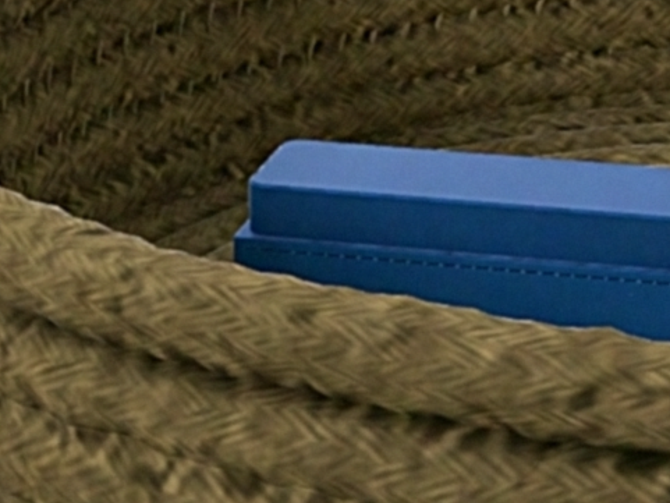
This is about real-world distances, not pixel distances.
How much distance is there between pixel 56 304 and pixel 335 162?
10.4 cm

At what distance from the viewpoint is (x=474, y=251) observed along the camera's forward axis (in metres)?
0.298

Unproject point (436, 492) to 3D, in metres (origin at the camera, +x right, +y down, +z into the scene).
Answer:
(0.007, 0.016, 0.192)

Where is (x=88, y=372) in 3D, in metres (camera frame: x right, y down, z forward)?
(-0.018, 0.009, 0.208)

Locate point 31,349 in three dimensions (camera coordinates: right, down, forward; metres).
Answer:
(-0.022, 0.007, 0.212)

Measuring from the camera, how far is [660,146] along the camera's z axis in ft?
1.199

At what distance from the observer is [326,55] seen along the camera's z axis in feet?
1.198

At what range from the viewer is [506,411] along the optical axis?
189 mm

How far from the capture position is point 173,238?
340mm

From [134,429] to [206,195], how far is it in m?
0.149

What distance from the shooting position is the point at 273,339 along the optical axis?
0.196m

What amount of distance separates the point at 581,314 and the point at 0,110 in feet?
0.236

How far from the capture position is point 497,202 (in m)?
0.296

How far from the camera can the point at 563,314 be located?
297 millimetres

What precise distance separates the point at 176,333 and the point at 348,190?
0.101 meters

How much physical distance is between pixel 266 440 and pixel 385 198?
103 millimetres

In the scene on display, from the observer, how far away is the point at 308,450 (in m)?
0.196
